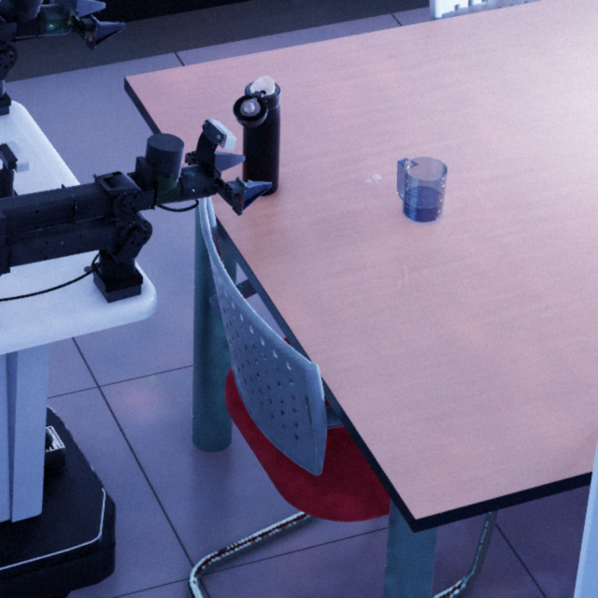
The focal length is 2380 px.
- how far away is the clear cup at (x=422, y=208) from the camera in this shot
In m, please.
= 4.17
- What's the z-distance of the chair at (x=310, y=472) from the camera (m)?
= 3.99
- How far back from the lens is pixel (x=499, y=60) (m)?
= 4.64
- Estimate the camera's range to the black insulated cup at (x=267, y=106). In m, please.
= 4.10
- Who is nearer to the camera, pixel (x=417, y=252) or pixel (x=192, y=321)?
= pixel (x=417, y=252)
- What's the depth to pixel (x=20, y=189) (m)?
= 4.24
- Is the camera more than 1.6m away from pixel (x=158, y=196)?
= Yes.
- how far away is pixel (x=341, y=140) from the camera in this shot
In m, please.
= 4.40
